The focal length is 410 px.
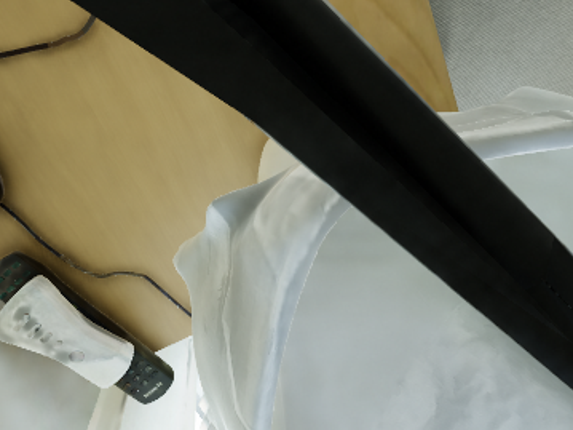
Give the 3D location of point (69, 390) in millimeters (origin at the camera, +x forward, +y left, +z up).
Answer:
(455, 252, -204)

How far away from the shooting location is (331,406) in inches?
9.86

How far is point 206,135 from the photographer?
0.373 metres

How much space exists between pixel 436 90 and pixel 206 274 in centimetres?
33.6

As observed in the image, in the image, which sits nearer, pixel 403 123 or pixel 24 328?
pixel 403 123

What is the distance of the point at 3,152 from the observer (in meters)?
0.344

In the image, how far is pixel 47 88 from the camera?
0.334 m

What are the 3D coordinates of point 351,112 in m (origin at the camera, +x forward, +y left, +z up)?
(0.020, -0.003, 0.005)

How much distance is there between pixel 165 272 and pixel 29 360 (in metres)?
0.178

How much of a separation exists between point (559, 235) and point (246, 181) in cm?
26.0

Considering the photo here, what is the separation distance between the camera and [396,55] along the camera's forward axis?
15.05 inches

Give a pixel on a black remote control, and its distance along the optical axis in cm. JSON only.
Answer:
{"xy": [3, 282], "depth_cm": 35.9}

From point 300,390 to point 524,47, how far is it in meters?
1.285

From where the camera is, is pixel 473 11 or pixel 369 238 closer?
pixel 369 238

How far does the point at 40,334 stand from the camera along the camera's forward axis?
355mm

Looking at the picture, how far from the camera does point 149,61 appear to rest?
343 mm

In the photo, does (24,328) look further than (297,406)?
Yes

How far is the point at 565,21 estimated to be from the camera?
1192mm
